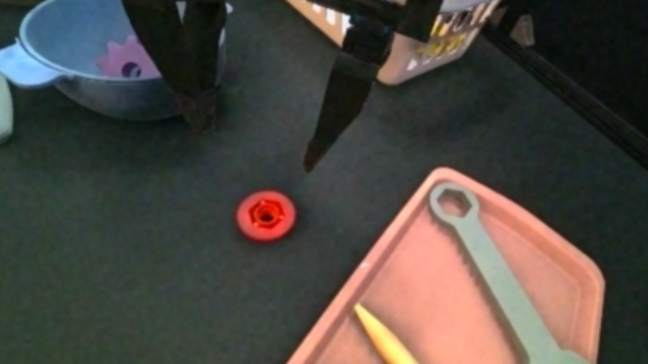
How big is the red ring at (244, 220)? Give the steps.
Actual size ≈ 3.6 cm
Edge pixels: (237, 215), (295, 215)
Apparent size = 295 - 237 = 58 px
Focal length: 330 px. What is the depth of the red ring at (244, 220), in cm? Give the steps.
Depth = focal length · actual size / apparent size = 330 · 3.6 / 58 = 20.5 cm
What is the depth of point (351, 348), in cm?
18.5
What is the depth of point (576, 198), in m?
0.309
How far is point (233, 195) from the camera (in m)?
0.228
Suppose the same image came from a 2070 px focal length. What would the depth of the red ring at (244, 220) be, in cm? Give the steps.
Depth = focal length · actual size / apparent size = 2070 · 3.6 / 58 = 128.5 cm
